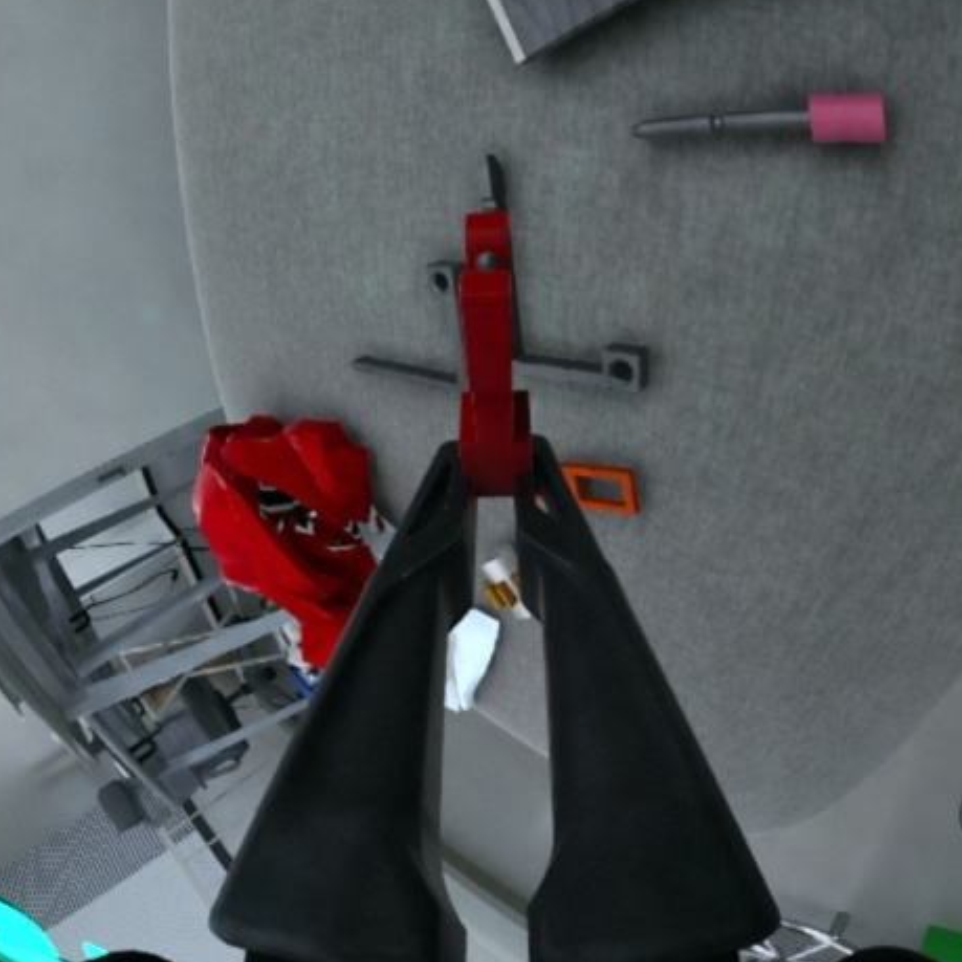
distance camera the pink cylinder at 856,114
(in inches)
3.4 inches.
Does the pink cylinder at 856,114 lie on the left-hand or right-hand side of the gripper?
Right.
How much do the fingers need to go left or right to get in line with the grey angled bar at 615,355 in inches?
1.2 inches right.
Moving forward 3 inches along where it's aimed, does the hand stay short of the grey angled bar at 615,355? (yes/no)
No.
